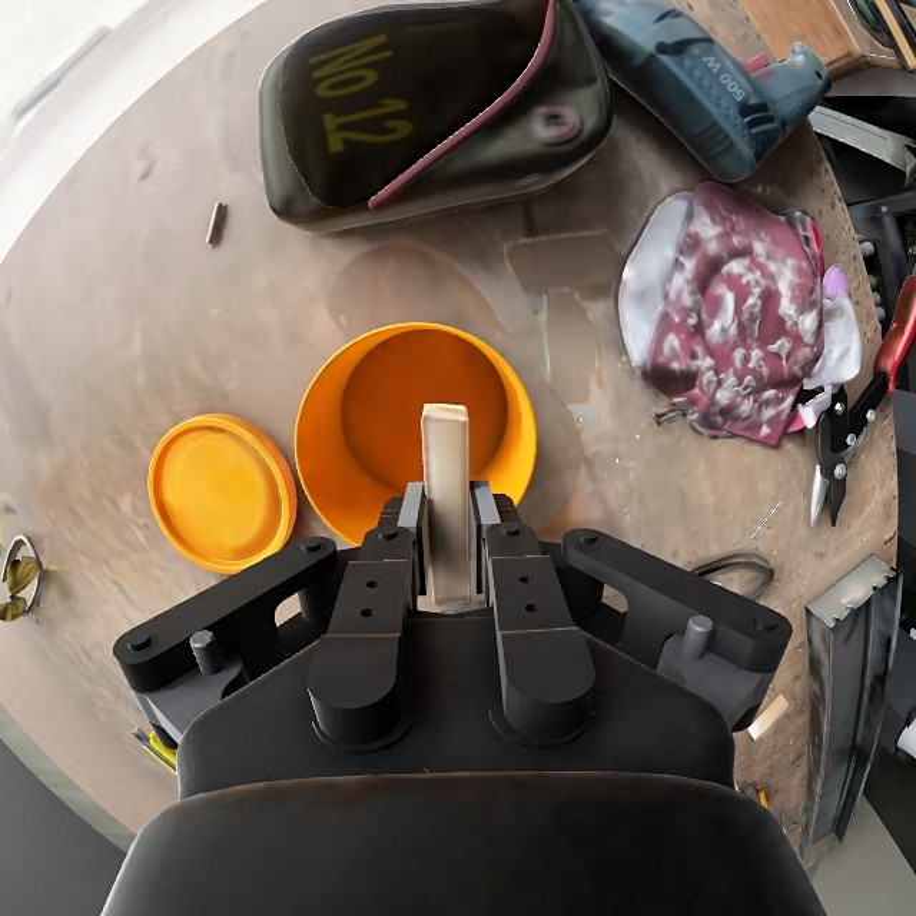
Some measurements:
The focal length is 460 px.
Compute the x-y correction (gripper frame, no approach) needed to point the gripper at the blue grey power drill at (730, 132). Right by 166 millimeters / up by 189 millimeters
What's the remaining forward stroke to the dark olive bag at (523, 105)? 91 millimeters
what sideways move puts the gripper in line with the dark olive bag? Right by 38 millimeters
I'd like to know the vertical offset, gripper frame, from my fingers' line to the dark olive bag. Up by 179 millimeters
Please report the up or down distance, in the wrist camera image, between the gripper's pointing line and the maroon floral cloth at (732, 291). Up by 91 millimeters
